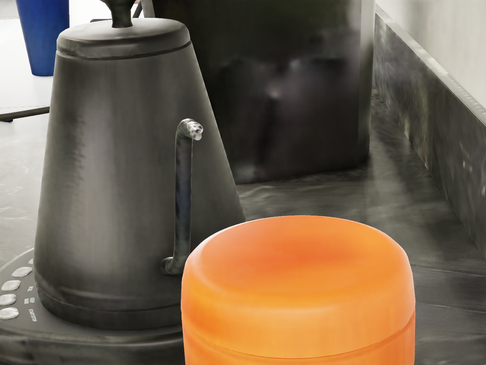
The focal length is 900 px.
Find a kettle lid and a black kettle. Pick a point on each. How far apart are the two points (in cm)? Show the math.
Kettle lid: pixel (134, 41), depth ≈ 50.9 cm
Black kettle: pixel (111, 200), depth ≈ 51.8 cm
Difference in the image plane ≈ 9.1 cm
Depth difference = 51.8 - 50.9 = 0.9 cm
Straight-line distance = √(difference in the image plane² + depth difference²) = √(9.1² + 0.9²) = 9.1 cm
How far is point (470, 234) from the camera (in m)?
0.71
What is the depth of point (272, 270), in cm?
26.7
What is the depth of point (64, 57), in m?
0.52
